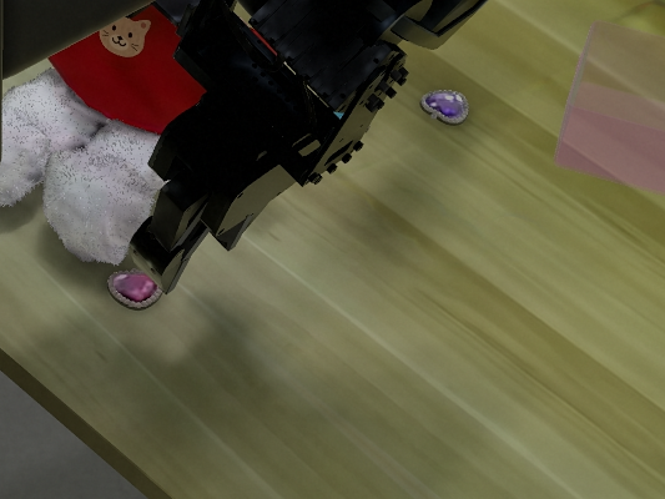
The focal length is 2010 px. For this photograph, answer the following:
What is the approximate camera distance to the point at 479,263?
124.5 centimetres

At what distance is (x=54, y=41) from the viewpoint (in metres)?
0.865

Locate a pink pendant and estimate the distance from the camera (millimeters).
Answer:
(135, 298), 1182 millimeters

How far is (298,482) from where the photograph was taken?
110.4 cm

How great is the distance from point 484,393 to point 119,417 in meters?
0.212

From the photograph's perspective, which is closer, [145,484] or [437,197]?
[145,484]

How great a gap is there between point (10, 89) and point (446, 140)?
0.938ft

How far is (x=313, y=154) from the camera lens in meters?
1.031

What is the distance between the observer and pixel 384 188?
4.212 feet

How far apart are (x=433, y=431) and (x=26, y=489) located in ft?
3.117

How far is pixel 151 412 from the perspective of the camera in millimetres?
1128

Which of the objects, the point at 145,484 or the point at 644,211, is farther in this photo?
the point at 644,211

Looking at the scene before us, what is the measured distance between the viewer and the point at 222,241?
116.6cm

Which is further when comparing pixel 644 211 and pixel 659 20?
pixel 659 20

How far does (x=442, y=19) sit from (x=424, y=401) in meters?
0.254

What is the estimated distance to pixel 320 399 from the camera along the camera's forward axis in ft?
3.771

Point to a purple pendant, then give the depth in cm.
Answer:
(451, 115), 133.6 cm

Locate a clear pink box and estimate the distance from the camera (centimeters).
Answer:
[660,110], 137.0 centimeters

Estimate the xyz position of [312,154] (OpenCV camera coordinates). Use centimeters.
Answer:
(-1.0, -4.9, 103.1)

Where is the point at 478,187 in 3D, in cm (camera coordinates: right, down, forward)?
(9.4, -4.0, 129.5)
